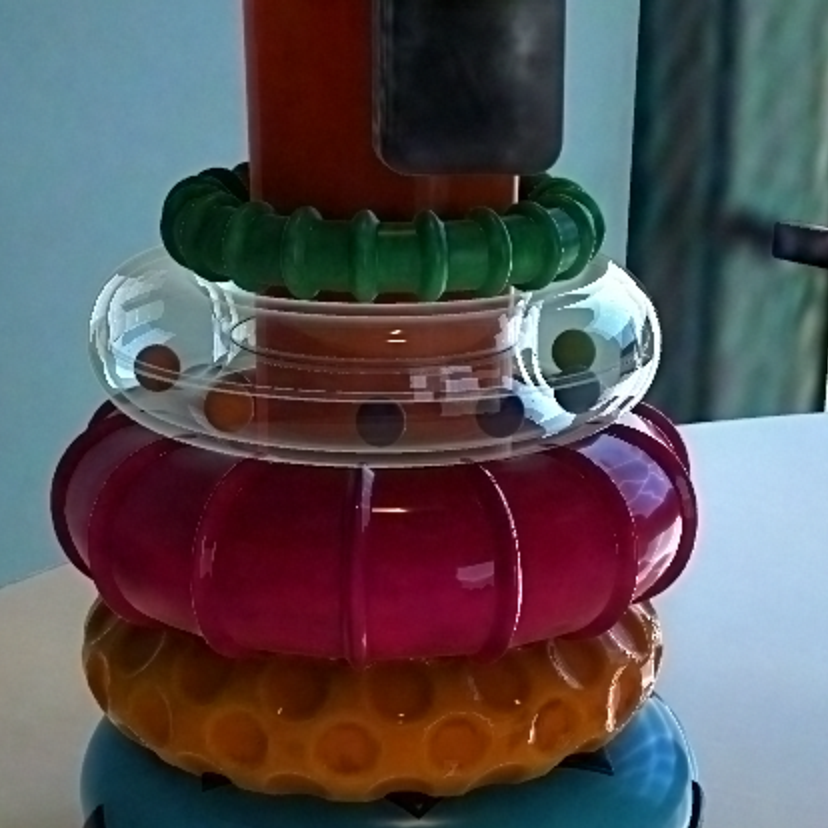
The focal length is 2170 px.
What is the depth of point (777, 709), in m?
0.481
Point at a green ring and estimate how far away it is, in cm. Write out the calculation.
Location: (205, 231)
Edge pixels: (160, 228), (603, 242)
Apparent size = √((603 - 160)² + (242 - 228)²) = 443 px
Real size ≈ 6.2 cm
Distance from the camera = focal length × real size / apparent size = 2170 × 6.2 / 443 = 30.4 cm
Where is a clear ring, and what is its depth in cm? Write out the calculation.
Location: (449, 409)
Edge pixels: (88, 352), (657, 363)
Apparent size = √((657 - 88)² + (363 - 352)²) = 569 px
Real size ≈ 7.9 cm
Distance from the camera = focal length × real size / apparent size = 2170 × 7.9 / 569 = 30.1 cm
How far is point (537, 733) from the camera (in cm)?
30.5
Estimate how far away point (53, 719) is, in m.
0.462
